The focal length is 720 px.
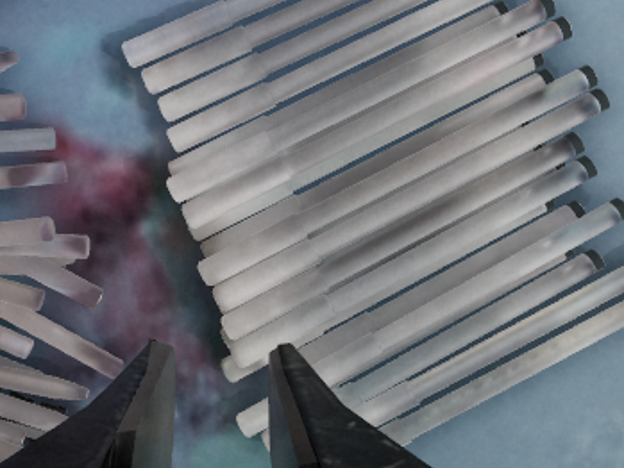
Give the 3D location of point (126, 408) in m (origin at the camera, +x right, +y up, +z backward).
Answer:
(-0.026, -0.025, -0.101)

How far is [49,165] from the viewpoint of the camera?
0.269 m

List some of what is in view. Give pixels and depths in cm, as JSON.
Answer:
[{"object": "finished pen", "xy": [614, 315], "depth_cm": 28.9}, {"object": "stacked pen", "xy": [263, 343], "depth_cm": 27.2}]

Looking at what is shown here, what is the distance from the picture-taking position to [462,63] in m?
0.272

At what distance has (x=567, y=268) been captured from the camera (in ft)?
0.940

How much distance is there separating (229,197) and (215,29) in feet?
0.207

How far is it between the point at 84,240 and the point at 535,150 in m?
0.167

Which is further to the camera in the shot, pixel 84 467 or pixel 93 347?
pixel 93 347

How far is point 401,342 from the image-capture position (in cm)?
27.8

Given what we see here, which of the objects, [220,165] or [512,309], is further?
[512,309]

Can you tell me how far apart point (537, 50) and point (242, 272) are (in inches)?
5.21

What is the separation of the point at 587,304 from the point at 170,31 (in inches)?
7.32

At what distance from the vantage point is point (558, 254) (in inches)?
10.95

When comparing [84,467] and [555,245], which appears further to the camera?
[555,245]

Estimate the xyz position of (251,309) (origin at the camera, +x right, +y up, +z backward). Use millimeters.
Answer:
(-23, -29, -271)

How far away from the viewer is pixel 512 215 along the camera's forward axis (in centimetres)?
27.4

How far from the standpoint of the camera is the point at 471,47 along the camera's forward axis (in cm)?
26.5

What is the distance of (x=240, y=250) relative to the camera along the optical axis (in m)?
0.268
